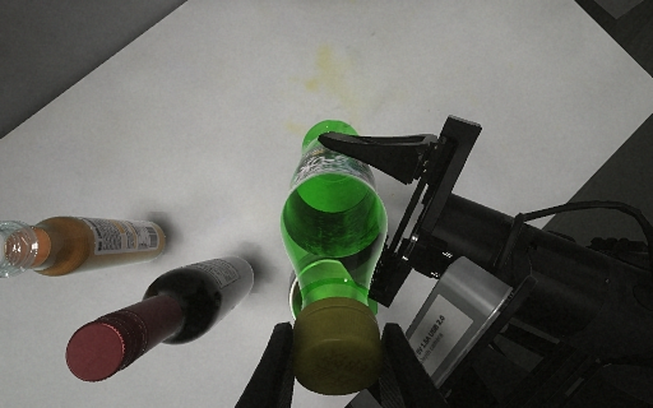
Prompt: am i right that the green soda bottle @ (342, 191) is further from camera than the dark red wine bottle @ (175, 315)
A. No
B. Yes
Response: A

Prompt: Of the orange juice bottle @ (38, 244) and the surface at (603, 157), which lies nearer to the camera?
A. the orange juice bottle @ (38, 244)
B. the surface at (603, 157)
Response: A

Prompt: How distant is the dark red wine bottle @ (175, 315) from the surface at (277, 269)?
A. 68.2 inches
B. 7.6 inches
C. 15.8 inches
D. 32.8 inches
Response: B

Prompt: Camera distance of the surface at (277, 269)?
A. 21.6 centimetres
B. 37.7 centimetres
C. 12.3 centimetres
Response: B

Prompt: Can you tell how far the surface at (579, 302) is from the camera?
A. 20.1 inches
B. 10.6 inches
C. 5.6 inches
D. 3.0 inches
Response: C

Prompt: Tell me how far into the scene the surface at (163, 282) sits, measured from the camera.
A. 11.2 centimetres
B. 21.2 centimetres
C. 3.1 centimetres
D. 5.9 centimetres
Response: B

